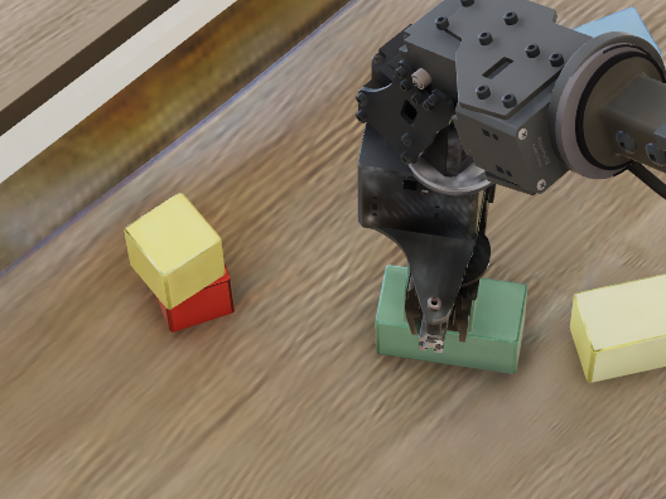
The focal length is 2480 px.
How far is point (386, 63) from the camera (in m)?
0.905
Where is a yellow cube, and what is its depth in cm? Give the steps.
Pixel: (187, 247)
Edges: (150, 211), (200, 289)
Span in the image = sqrt((200 - 150)^2 + (289 - 211)^2) = 93 px
True span: about 4.0 cm
Depth = focal length * true span / span in the image = 2480 * 4.0 / 93 = 106.7 cm
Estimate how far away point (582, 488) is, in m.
1.026
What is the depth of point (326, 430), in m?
1.036
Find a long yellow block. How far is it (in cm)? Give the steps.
Pixel: (660, 315)
Edges: (639, 278), (659, 367)
Span in the image = sqrt((659 - 639)^2 + (367 - 278)^2) = 91 px
True span: about 4.0 cm
Depth = focal length * true span / span in the image = 2480 * 4.0 / 91 = 109.0 cm
